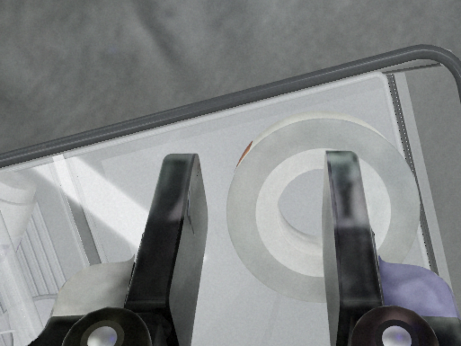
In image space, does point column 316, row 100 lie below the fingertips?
No.

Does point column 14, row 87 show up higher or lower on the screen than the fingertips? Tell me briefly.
In the camera image, point column 14, row 87 appears higher than the fingertips.

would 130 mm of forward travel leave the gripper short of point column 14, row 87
No.

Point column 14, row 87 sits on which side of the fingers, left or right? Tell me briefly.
The answer is left.

